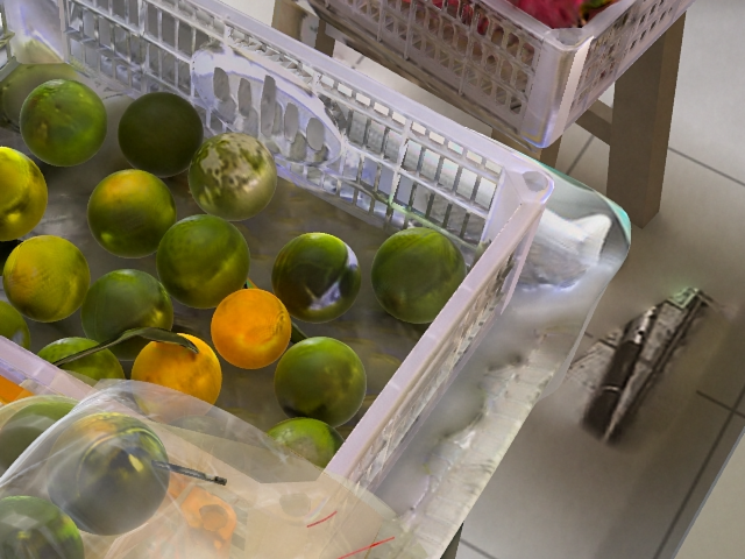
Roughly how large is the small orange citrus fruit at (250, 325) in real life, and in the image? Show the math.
True size ≈ 5.1 cm
Opposite edges: (250, 288), (250, 369)
Size in pixels = 369 - 288 = 81 px
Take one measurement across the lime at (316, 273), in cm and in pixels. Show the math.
True size ≈ 5.9 cm
Opposite edges: (316, 232), (316, 323)
Size in pixels = 323 - 232 = 91 px
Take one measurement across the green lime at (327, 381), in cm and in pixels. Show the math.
True size ≈ 5.7 cm
Opposite edges: (276, 370), (365, 390)
Size in pixels = √((365 - 276)² + (390 - 370)²) = 91 px
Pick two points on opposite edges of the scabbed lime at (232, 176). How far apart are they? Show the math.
True size ≈ 5.9 cm
Opposite edges: (191, 162), (274, 190)
Size in pixels = √((274 - 191)² + (190 - 162)²) = 88 px
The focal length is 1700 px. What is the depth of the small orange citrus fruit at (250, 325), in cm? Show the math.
Distance from the camera = focal length × true size / size in pixels = 1700 × 5.1 / 81 = 107.0 cm
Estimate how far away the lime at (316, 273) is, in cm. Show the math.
Distance from the camera = focal length × true size / size in pixels = 1700 × 5.9 / 91 = 110.2 cm
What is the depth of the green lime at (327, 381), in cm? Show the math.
Distance from the camera = focal length × true size / size in pixels = 1700 × 5.7 / 91 = 106.5 cm
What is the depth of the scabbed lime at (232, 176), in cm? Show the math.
Distance from the camera = focal length × true size / size in pixels = 1700 × 5.9 / 88 = 114.0 cm
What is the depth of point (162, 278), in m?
1.103
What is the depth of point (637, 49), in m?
1.566
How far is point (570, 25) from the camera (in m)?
1.410
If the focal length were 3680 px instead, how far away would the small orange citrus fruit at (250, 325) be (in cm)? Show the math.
Distance from the camera = focal length × true size / size in pixels = 3680 × 5.1 / 81 = 231.7 cm
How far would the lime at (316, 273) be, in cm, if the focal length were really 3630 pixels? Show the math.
Distance from the camera = focal length × true size / size in pixels = 3630 × 5.9 / 91 = 235.4 cm
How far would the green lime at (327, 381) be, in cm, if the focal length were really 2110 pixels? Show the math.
Distance from the camera = focal length × true size / size in pixels = 2110 × 5.7 / 91 = 132.2 cm
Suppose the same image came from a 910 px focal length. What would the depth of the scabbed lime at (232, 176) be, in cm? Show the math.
Distance from the camera = focal length × true size / size in pixels = 910 × 5.9 / 88 = 61.0 cm
